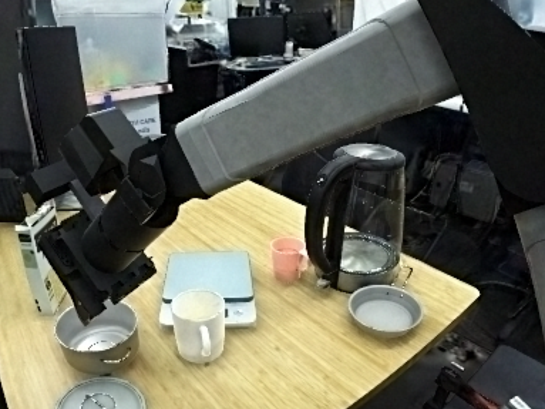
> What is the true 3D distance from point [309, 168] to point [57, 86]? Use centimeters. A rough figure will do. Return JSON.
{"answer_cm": 100}
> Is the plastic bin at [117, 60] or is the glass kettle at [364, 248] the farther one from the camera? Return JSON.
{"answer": "plastic bin"}
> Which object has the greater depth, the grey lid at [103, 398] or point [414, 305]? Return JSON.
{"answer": "point [414, 305]"}
